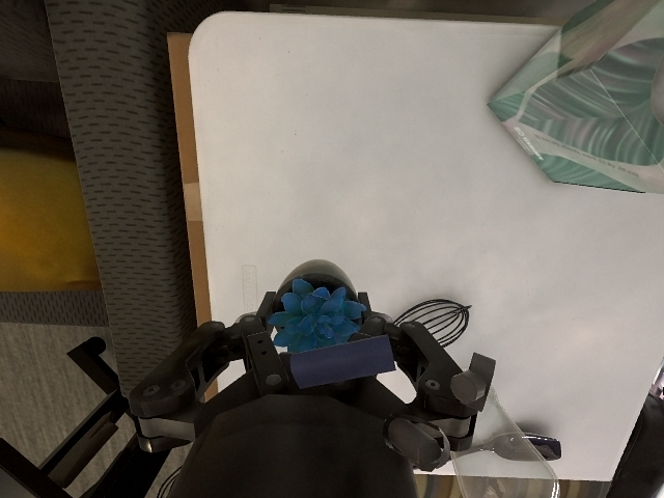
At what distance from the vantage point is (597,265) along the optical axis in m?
0.354

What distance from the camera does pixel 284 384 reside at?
11.5 cm

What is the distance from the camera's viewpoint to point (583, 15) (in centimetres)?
25.8

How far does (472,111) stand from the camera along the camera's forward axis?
1.008 feet

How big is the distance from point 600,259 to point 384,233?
0.864 feet

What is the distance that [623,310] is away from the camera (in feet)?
1.219

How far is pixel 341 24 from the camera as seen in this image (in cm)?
28.6

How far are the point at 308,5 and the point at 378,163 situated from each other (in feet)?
1.932

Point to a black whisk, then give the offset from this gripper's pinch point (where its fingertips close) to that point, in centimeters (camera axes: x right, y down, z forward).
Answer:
[463,311], offset (16.6, 3.5, 12.7)

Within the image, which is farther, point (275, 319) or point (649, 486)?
point (649, 486)

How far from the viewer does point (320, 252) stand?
35.3 centimetres

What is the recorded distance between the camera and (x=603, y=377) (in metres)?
0.401

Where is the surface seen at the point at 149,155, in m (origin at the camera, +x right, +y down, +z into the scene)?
(-0.234, -0.121, 0.375)

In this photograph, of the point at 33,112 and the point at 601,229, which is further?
the point at 33,112

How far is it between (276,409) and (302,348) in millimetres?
100

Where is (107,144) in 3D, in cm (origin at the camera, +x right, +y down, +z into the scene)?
(-28.5, -13.2, 37.1)

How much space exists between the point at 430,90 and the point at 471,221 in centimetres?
15.0

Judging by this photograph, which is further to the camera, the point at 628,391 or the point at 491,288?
the point at 628,391
